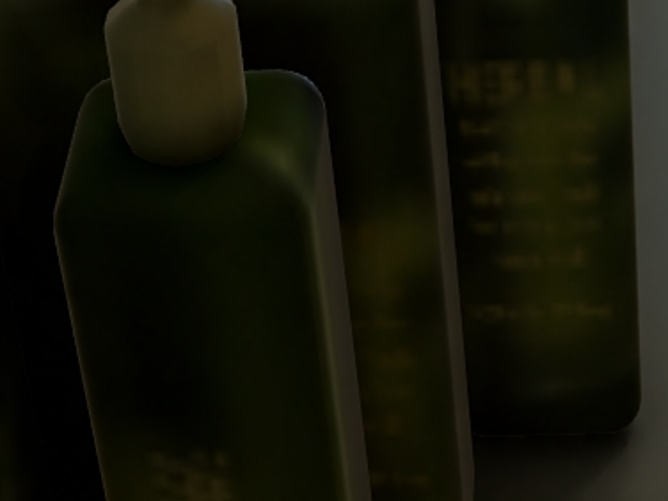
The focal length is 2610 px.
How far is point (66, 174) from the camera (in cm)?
48.3
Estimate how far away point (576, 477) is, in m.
0.66
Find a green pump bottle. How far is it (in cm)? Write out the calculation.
Location: (151, 196)
Edge pixels: (62, 176), (328, 138)
Apparent size = sqrt((328 - 62)**2 + (176 - 138)**2) = 269 px
Physical size ~ 5.0 cm
Depth = focal length * physical size / apparent size = 2610 * 5.0 / 269 = 48.5 cm
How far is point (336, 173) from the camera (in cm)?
54.9
